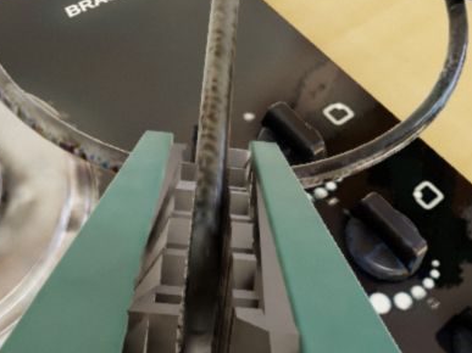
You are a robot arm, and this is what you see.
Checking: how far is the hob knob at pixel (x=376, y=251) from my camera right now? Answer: 20.5 cm
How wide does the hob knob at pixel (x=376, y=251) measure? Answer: 3.6 cm
